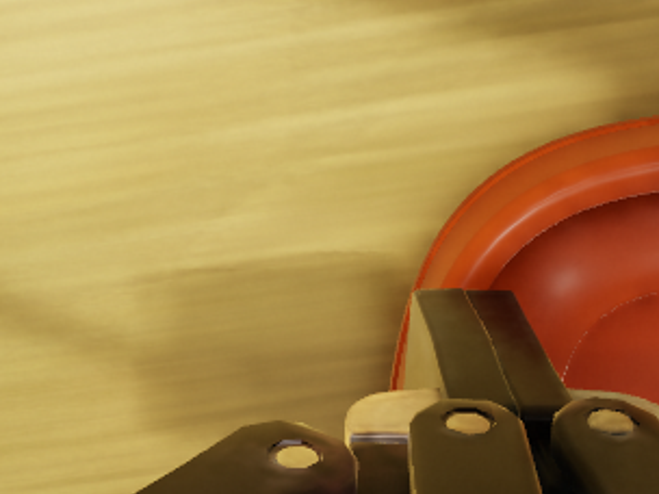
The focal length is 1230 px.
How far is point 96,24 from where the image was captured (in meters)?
0.167

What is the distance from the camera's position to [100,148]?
6.81 inches

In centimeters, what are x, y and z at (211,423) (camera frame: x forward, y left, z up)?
(19.1, 1.8, -2.8)

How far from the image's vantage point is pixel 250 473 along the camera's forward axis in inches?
4.56

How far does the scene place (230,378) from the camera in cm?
18.8

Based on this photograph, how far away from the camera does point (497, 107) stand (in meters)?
0.175

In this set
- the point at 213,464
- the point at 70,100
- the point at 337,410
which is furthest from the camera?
the point at 337,410

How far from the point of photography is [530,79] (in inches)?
6.85

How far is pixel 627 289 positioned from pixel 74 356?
82 millimetres

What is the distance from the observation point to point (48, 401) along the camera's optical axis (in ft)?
0.615

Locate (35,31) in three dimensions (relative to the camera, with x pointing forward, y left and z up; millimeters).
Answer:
(166, 40, 29)

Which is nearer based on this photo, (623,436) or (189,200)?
(623,436)

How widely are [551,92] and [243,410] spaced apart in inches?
2.63

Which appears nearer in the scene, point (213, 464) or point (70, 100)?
point (213, 464)

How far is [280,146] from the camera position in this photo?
0.574ft

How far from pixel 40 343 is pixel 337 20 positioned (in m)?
0.065

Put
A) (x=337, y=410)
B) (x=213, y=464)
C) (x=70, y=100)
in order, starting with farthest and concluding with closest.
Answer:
(x=337, y=410), (x=70, y=100), (x=213, y=464)

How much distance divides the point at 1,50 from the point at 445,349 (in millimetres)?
73

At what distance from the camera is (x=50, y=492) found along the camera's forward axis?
7.61 inches

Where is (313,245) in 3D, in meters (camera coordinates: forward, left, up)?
(0.181, 0.002, 0.000)

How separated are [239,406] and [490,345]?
2.11 inches

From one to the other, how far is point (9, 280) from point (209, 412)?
37 millimetres
